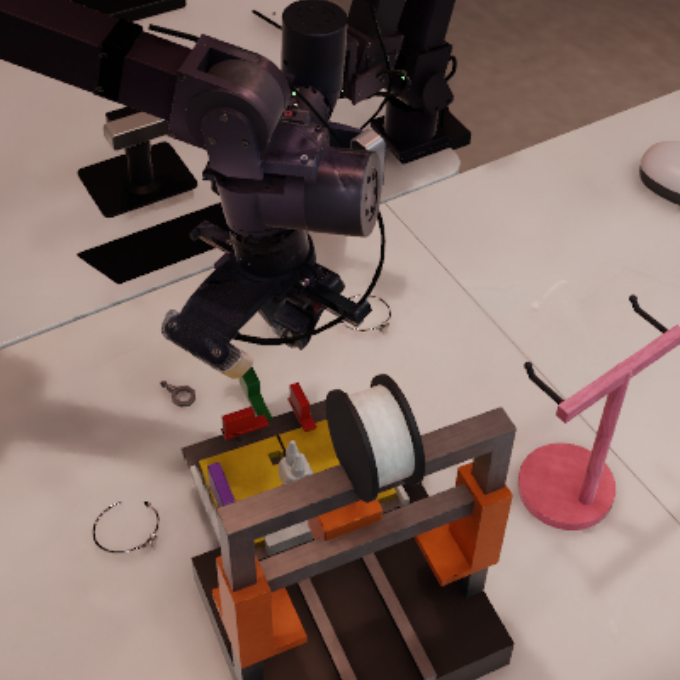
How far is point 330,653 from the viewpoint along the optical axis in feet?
2.747

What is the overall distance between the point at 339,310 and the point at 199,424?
232 millimetres

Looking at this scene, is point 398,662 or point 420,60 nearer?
point 398,662

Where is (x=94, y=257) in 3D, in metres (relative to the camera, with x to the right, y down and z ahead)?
(-0.252, -0.085, 1.171)

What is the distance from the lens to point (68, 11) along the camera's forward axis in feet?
2.469

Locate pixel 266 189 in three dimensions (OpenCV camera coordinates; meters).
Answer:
(-0.052, -0.105, 0.786)

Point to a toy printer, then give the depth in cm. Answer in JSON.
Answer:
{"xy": [340, 592], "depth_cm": 87.8}

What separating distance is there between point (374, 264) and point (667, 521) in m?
0.394

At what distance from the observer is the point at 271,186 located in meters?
0.792

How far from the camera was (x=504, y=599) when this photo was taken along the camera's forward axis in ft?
2.996

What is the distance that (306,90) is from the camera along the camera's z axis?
3.488 feet

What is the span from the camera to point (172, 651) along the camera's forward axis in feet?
2.896

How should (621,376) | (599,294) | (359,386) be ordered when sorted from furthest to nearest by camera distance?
(599,294)
(359,386)
(621,376)

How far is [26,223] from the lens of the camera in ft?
3.938

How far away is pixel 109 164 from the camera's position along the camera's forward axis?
4.129 feet

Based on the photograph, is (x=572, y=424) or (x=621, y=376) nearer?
(x=621, y=376)

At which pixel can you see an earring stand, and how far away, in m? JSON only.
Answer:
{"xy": [553, 495], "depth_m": 0.966}

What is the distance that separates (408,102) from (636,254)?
11.51 inches

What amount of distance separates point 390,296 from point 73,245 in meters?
0.334
